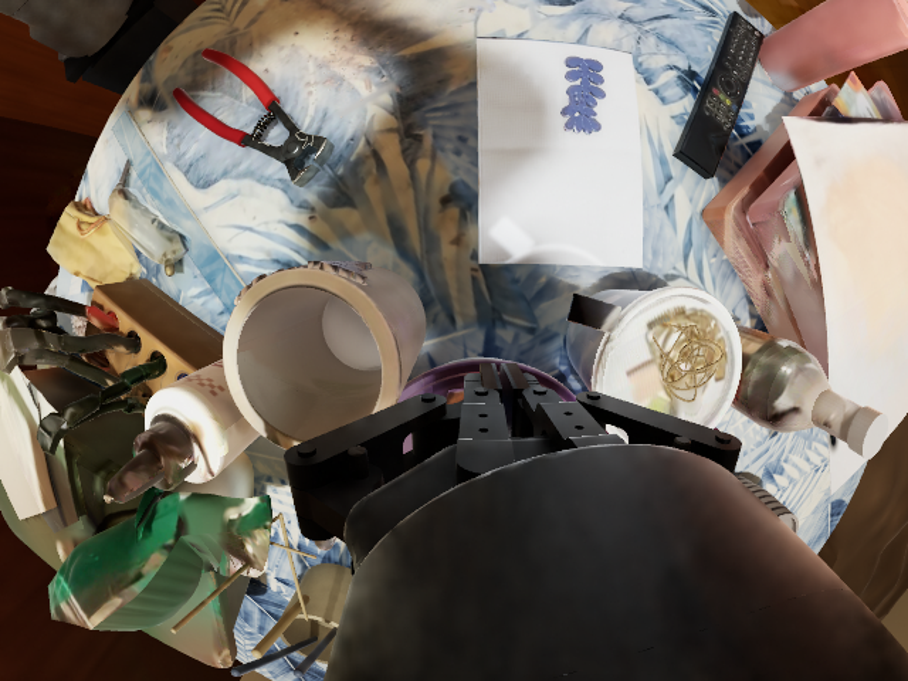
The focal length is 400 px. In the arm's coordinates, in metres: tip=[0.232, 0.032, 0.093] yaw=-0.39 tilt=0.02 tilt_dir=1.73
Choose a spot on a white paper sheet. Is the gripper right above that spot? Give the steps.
White paper sheet: at (576, 186)
Spot straight below the gripper: (479, 324)
Error right in the picture ≈ 0.082 m
Error up in the picture ≈ 0.120 m
Picture right, in the arm's axes = (cos(yaw), sin(yaw)) = (cos(-0.39), sin(-0.39)) = (0.925, -0.380)
Picture up, in the arm's axes = (-sin(yaw), cos(yaw)) = (0.380, 0.925)
Move = error right × picture right + error up × picture up = 0.082 × (0.925, -0.380) + 0.120 × (0.380, 0.925) = (0.121, 0.080) m
Goal = tip + move = (0.232, 0.032) + (0.121, 0.080) = (0.353, 0.112) m
Length of the move = √(0.121² + 0.080²) = 0.145 m
Lined up (within 0.02 m)? 0.145 ≥ 0.02, so no
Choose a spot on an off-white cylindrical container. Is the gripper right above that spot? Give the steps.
Off-white cylindrical container: at (280, 338)
Spot straight below the gripper: (479, 324)
Error right in the picture ≈ -0.135 m
Error up in the picture ≈ 0.007 m (as if seen from straight overhead; perspective puts the point's pixel below the landing spot)
Picture right, in the arm's axes = (cos(yaw), sin(yaw)) = (cos(-0.39), sin(-0.39)) = (0.925, -0.380)
Picture up, in the arm's axes = (-sin(yaw), cos(yaw)) = (0.380, 0.925)
Move = error right × picture right + error up × picture up = -0.135 × (0.925, -0.380) + 0.007 × (0.380, 0.925) = (-0.122, 0.058) m
Goal = tip + move = (0.232, 0.032) + (-0.122, 0.058) = (0.110, 0.090) m
Length of the move = √((-0.122)² + 0.058²) = 0.135 m
Lined up (within 0.02 m)? 0.135 ≥ 0.02, so no
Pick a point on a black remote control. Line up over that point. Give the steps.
Black remote control: at (705, 142)
Spot straight below the gripper: (479, 324)
Error right in the picture ≈ 0.210 m
Error up in the picture ≈ 0.175 m
Picture right, in the arm's axes = (cos(yaw), sin(yaw)) = (cos(-0.39), sin(-0.39)) = (0.925, -0.380)
Picture up, in the arm's axes = (-sin(yaw), cos(yaw)) = (0.380, 0.925)
Move = error right × picture right + error up × picture up = 0.210 × (0.925, -0.380) + 0.175 × (0.380, 0.925) = (0.261, 0.082) m
Goal = tip + move = (0.232, 0.032) + (0.261, 0.082) = (0.493, 0.114) m
Length of the move = √(0.261² + 0.082²) = 0.274 m
Lined up to begin with (within 0.02 m)? 0.274 ≥ 0.02, so no
